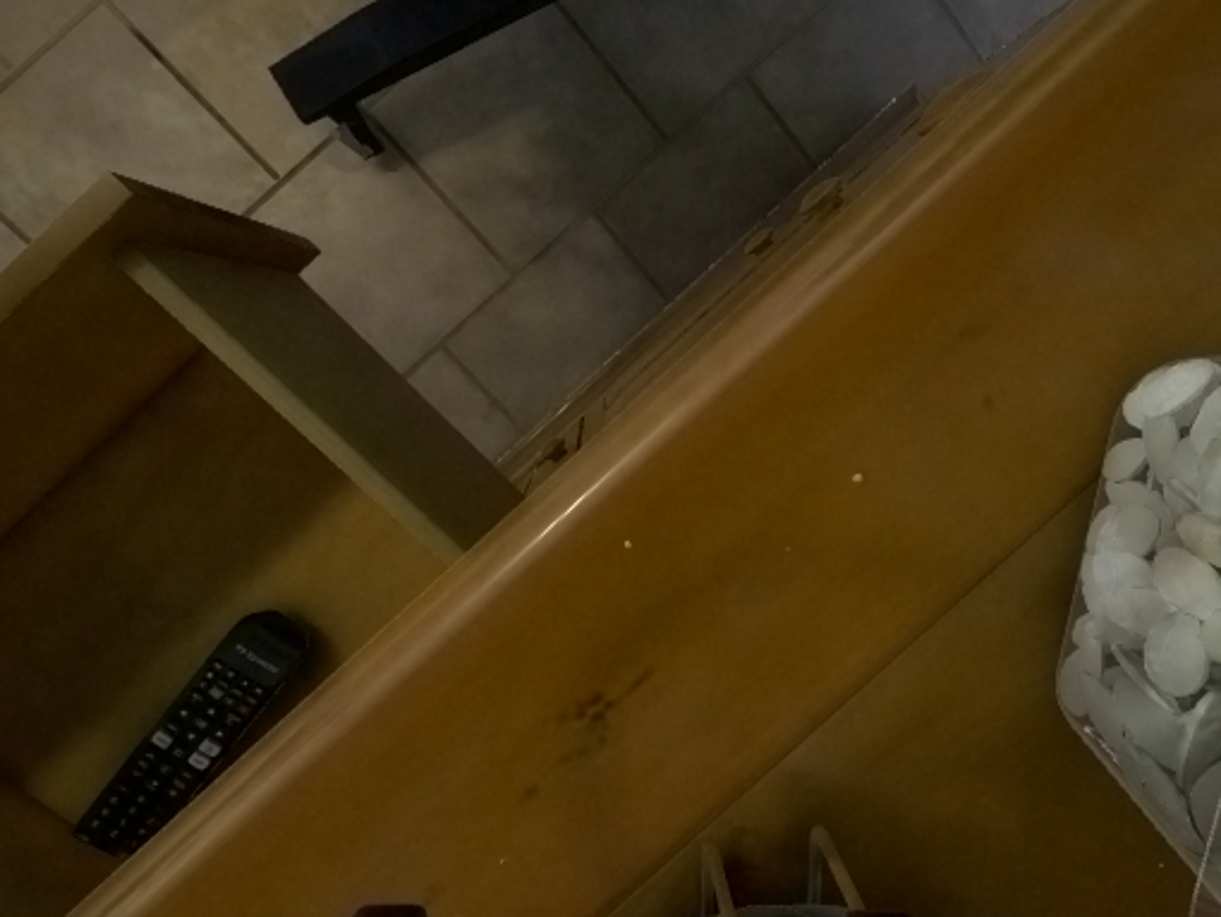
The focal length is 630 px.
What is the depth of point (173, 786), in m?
0.364
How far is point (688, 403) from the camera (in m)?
0.141
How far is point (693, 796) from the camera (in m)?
0.156
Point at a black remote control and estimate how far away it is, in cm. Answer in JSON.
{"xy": [262, 659], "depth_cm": 36.0}
